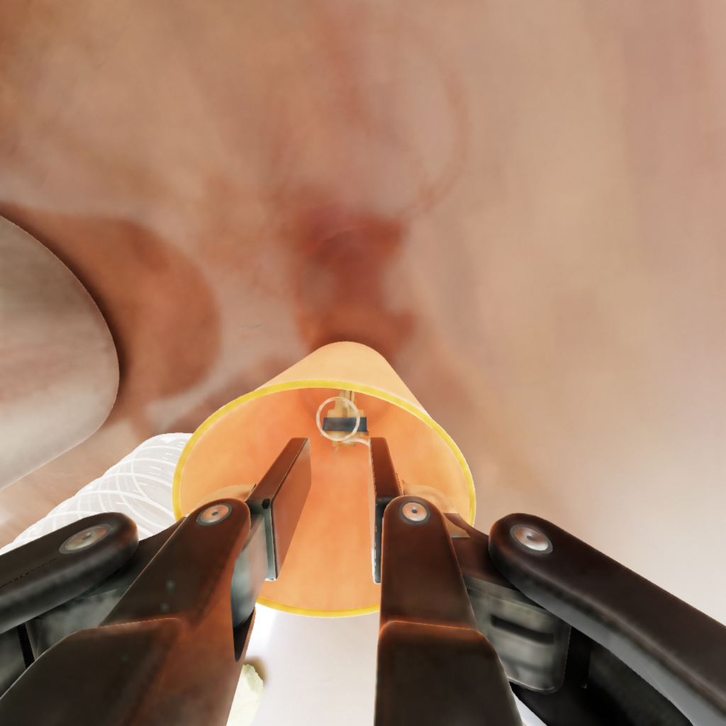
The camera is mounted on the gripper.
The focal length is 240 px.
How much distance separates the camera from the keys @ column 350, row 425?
It's 12.7 cm away.

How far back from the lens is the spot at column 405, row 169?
Approximately 10.9 cm.

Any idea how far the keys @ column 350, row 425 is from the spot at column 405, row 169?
approx 12.3 cm

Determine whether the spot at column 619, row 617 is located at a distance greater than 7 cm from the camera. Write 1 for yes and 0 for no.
0

